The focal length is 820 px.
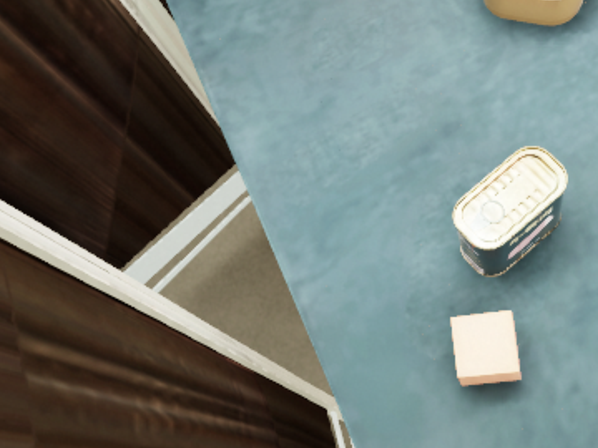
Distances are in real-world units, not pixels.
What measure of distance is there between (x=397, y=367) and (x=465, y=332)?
0.083 m

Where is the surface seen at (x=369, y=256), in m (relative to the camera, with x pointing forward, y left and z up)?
(0.756, -0.066, -0.030)

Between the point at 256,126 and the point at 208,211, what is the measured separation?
24.85 inches

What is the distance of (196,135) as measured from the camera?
126.0 centimetres

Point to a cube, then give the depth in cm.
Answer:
(474,354), 65.4 cm

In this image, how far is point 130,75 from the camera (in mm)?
1067

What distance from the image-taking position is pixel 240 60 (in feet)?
2.824

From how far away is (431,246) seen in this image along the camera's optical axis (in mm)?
744

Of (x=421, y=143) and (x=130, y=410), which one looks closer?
(x=130, y=410)

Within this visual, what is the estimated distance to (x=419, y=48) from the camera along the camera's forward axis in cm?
81.3

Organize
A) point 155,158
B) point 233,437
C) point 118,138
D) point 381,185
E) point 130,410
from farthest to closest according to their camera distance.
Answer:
point 155,158, point 118,138, point 381,185, point 233,437, point 130,410

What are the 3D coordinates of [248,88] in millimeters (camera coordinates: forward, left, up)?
(847, 51, 139)

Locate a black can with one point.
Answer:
(510, 219)

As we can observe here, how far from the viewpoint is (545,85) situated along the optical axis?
0.766 m

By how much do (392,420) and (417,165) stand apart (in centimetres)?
23.9

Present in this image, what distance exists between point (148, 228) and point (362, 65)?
0.647m

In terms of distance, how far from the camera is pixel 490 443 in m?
0.676

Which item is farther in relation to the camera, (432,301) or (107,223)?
(107,223)

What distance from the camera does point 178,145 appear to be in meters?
1.245
